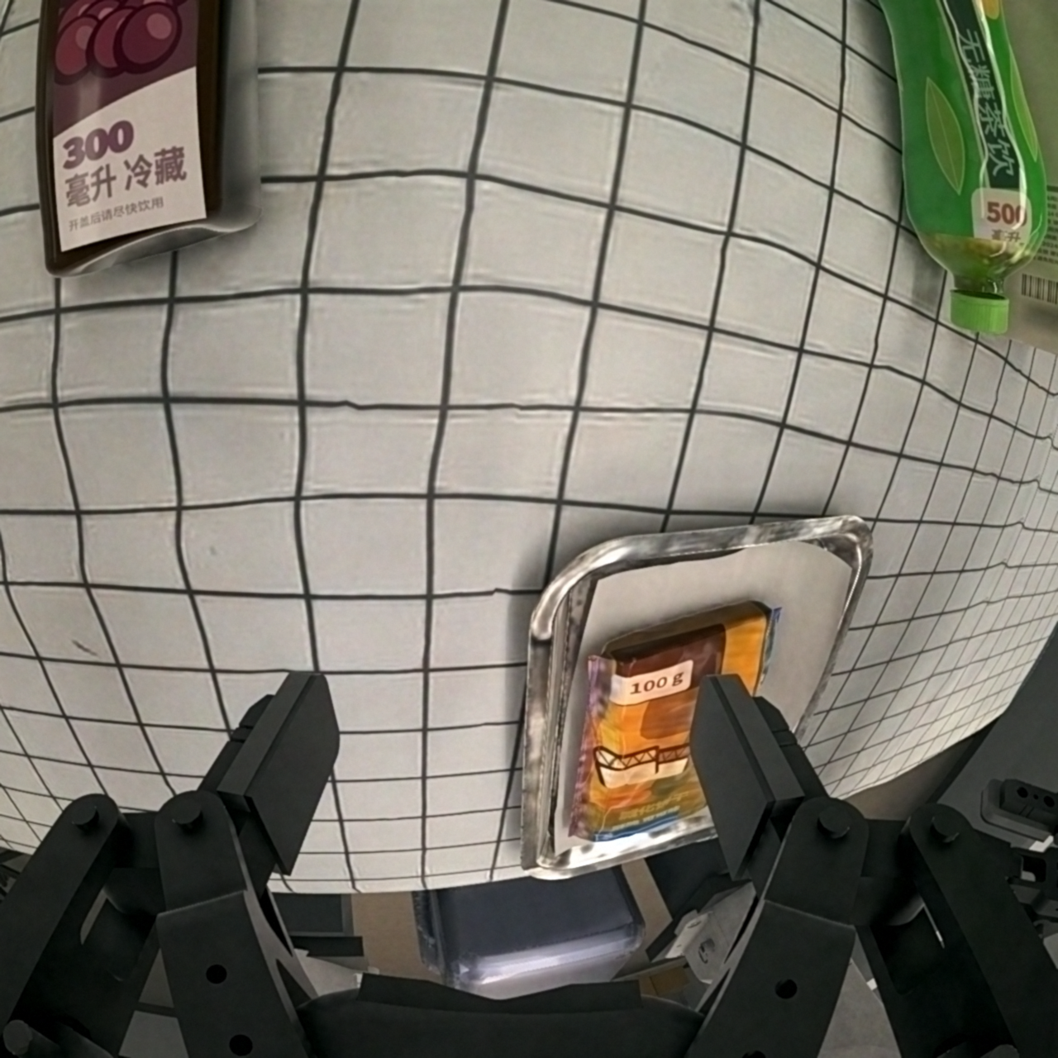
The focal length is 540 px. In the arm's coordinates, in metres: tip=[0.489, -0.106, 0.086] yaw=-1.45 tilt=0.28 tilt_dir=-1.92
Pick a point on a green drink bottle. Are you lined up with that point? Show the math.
Green drink bottle: at (966, 169)
Where the gripper would land: (453, 511)
Offset right in the image ~ 0.199 m
Offset up in the image ~ 0.152 m
Image right, in the arm's axes = (cos(yaw), sin(yaw)) = (cos(-1.45), sin(-1.45)) = (0.121, -0.993)
Image up, in the arm's axes = (-sin(yaw), cos(yaw)) = (0.993, 0.121)
Move = offset right * image right + offset up * image up = 0.199 * (0.121, -0.993) + 0.152 * (0.993, 0.121) = (0.175, -0.179) m
New position = tip + move = (0.489, -0.106) + (0.175, -0.179) = (0.664, -0.285) m
Length of the move = sqrt(0.175**2 + (-0.179)**2) = 0.250 m
Lined up (within 0.02 m)? 0.250 >= 0.02, so no
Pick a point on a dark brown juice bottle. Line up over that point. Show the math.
Dark brown juice bottle: at (144, 153)
Where the gripper would land: (453, 511)
Offset right in the image ~ -0.074 m
Offset up in the image ~ 0.123 m
Image right, in the arm's axes = (cos(yaw), sin(yaw)) = (cos(-1.45), sin(-1.45)) = (0.121, -0.993)
Image up, in the arm's axes = (-sin(yaw), cos(yaw)) = (0.993, 0.121)
Move = offset right * image right + offset up * image up = -0.074 * (0.121, -0.993) + 0.123 * (0.993, 0.121) = (0.113, 0.088) m
New position = tip + move = (0.489, -0.106) + (0.113, 0.088) = (0.602, -0.018) m
Length of the move = sqrt(0.113**2 + 0.088**2) = 0.143 m
Already lined up (within 0.02 m)? 0.143 >= 0.02, so no
